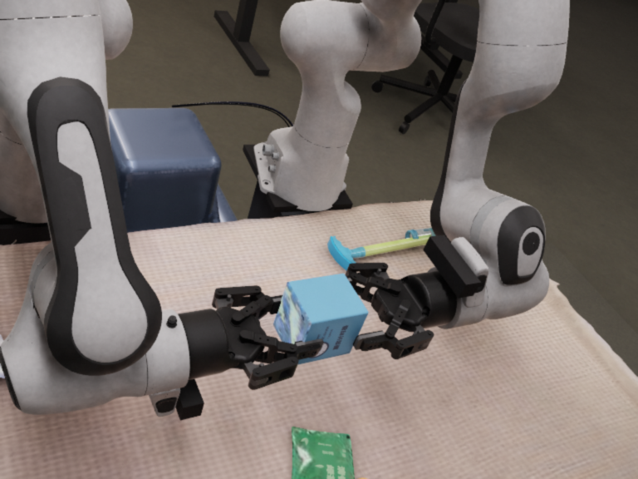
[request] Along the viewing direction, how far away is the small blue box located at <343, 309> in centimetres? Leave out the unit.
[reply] 81.5
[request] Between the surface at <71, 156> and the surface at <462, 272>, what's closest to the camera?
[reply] surface at <71, 156>
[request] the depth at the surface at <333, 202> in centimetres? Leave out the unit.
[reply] 135.3
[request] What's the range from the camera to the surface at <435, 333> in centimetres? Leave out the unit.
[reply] 117.2
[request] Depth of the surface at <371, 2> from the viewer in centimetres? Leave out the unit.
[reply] 103.0
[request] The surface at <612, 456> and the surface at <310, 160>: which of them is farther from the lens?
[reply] surface at <310, 160>
